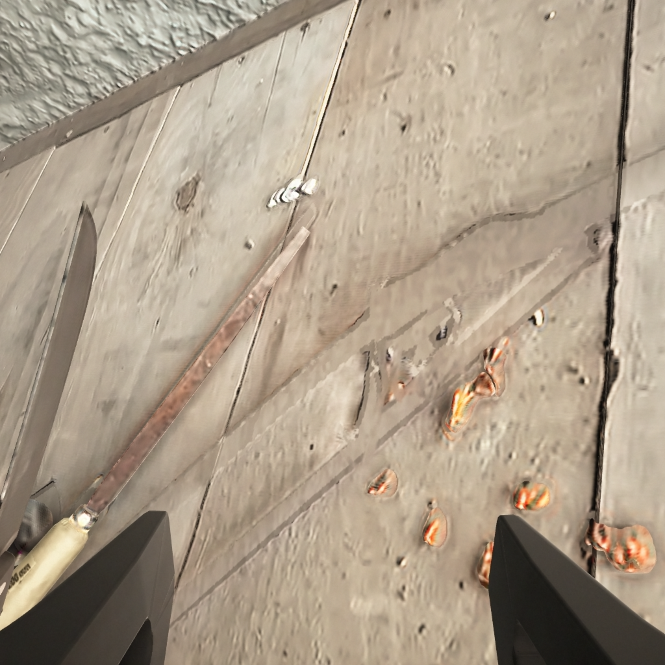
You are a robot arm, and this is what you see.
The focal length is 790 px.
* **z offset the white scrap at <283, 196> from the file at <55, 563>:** 0.066 m
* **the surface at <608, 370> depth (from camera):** 0.299 m
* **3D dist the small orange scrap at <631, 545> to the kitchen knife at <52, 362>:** 0.185 m
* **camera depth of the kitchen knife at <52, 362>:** 0.199 m
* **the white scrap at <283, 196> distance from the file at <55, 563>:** 0.250 m
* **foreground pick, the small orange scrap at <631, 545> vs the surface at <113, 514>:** the small orange scrap at <631, 545>
